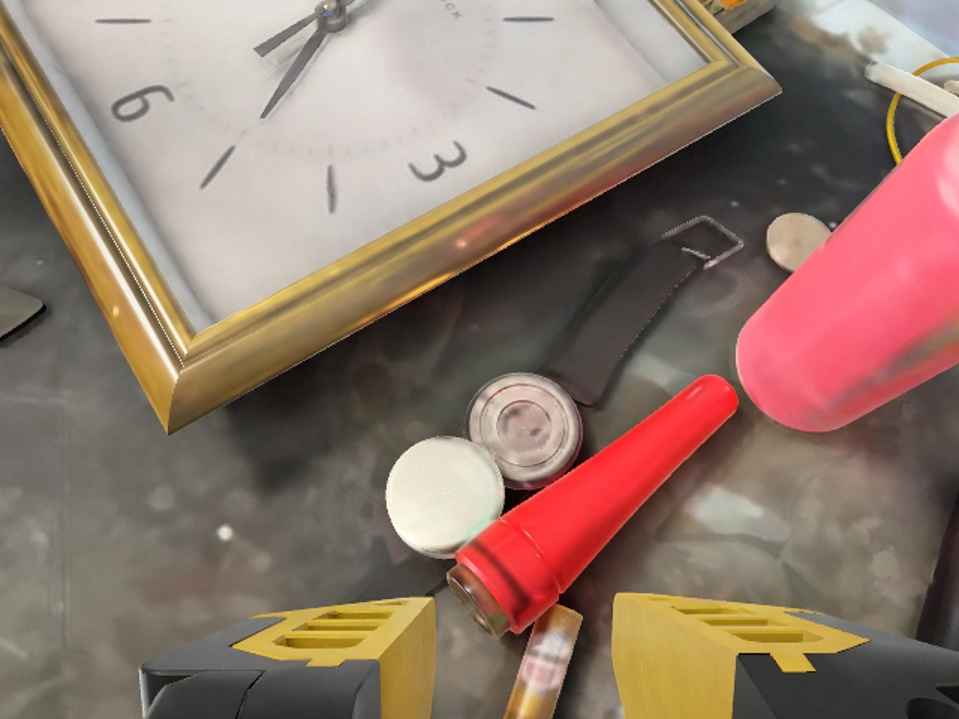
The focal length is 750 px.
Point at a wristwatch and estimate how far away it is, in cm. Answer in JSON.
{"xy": [519, 418], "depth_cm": 26.7}
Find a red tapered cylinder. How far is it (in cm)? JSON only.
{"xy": [582, 513], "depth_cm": 23.7}
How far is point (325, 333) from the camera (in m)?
0.244
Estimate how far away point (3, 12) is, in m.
0.278
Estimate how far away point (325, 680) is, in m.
0.072
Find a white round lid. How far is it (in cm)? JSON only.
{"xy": [430, 493], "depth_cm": 24.6}
